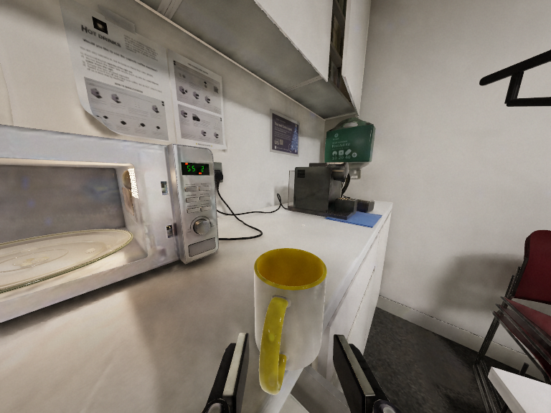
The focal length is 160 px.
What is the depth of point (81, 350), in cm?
18.0
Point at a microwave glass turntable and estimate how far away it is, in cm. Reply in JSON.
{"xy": [15, 258], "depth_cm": 27.8}
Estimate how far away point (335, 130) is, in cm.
127.0
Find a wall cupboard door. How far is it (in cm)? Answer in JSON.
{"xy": [356, 8], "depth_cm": 76.2}
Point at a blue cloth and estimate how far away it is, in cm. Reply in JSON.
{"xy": [370, 222], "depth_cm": 66.3}
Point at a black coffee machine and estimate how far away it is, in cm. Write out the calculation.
Location: (311, 188)
Edges: (322, 216), (324, 162)
Apparent size = √((324 − 322)² + (216 − 162)²) = 54 px
True size ≈ 26.0 cm
Distance from the camera = focal length × true size ÷ apparent size = 160 × 26.0 ÷ 54 = 77.0 cm
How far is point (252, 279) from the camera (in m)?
0.305
